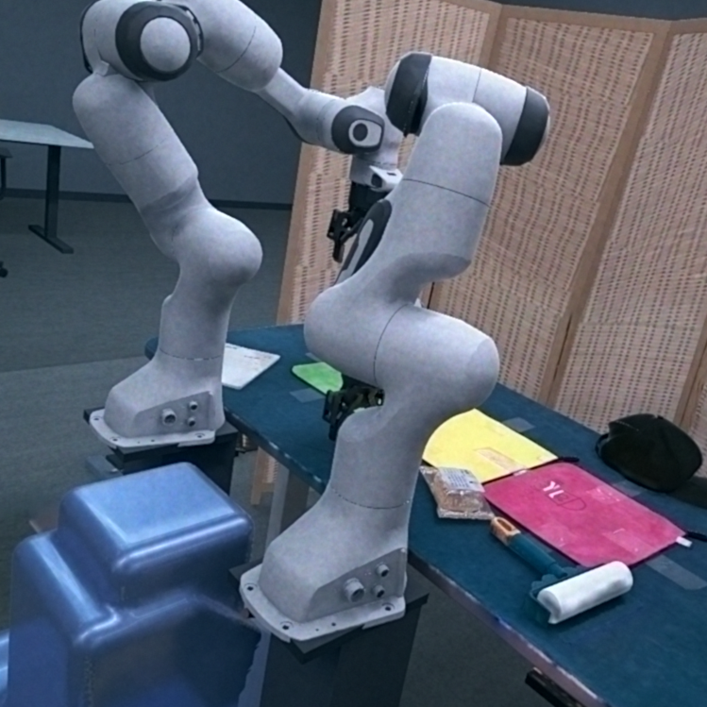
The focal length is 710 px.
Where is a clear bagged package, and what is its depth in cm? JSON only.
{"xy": [446, 482], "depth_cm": 119.4}
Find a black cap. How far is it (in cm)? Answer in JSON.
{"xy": [665, 460], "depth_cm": 141.8}
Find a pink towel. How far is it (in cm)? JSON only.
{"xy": [636, 532], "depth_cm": 123.5}
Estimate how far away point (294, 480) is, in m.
1.83
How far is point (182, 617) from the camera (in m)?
0.94
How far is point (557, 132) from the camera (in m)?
2.04
